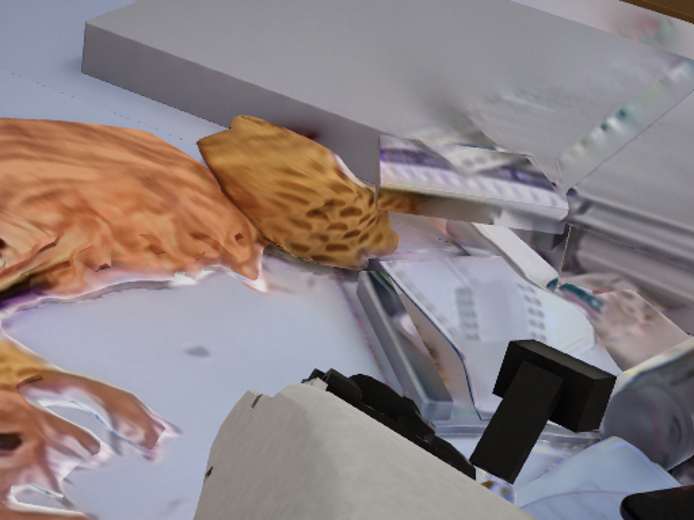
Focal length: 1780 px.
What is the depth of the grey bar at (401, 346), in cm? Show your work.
Physical size ≈ 2.7 cm
Edges: (386, 355), (419, 337)
Size in pixels = √((419 - 386)² + (355 - 337)²) = 38 px
Distance = focal length × physical size / size in pixels = 1780 × 2.7 / 38 = 126.5 cm
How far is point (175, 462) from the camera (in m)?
1.11
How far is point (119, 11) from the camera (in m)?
1.64
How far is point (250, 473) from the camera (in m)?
0.55
